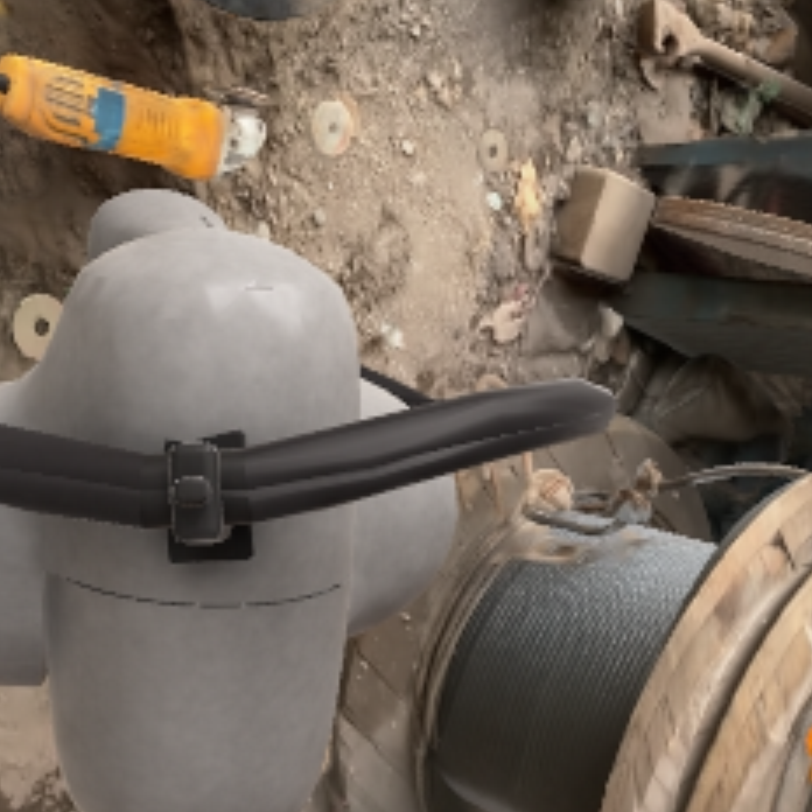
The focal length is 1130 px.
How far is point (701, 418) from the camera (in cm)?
163.8
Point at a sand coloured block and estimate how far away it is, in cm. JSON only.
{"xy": [610, 232], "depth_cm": 148.8}
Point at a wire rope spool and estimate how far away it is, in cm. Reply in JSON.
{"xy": [673, 750], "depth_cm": 111.9}
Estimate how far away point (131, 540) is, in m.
0.35
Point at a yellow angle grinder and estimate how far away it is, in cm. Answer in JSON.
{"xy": [43, 92], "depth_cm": 94.7}
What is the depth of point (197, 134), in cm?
104.6
